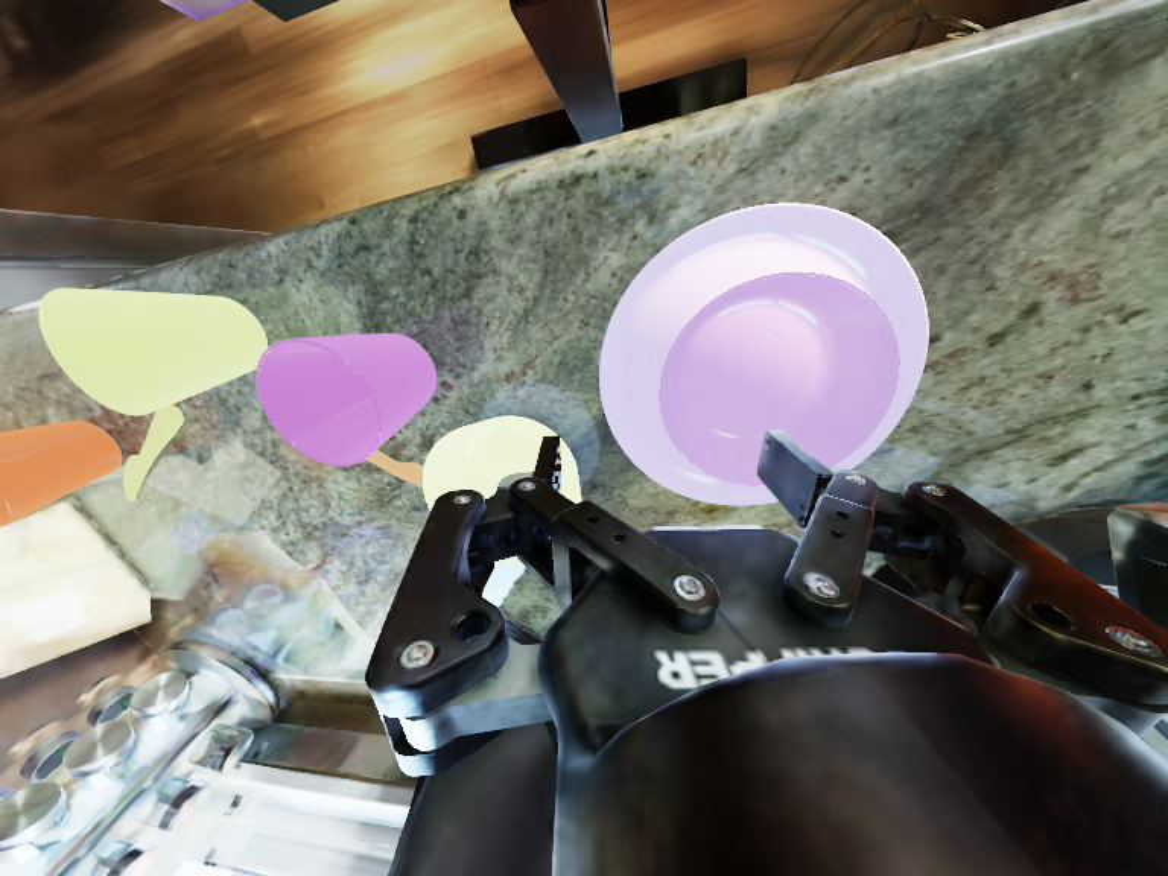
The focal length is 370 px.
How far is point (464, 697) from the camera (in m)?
0.065
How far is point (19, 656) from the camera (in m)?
0.383
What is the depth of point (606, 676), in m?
0.062
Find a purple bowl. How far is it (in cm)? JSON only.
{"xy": [837, 353], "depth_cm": 22.1}
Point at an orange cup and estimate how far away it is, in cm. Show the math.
Pixel: (66, 458)
Opposite edges: (31, 427), (64, 495)
Size in pixels = √((64 - 31)² + (495 - 427)²) = 76 px
Actual size ≈ 6.6 cm
Depth = focal length × actual size / size in pixels = 370 × 6.6 / 76 = 32.1 cm
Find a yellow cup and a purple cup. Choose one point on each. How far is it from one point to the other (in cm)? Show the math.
Yellow cup: at (139, 330), depth ≈ 21.2 cm
Purple cup: at (332, 397), depth ≈ 25.7 cm
Gap across the image ≈ 8.8 cm
Depth gap = 25.7 - 21.2 = 4.5 cm
Straight-line distance = √(gap across the image² + depth gap²) = √(8.8² + 4.5²) = 9.9 cm
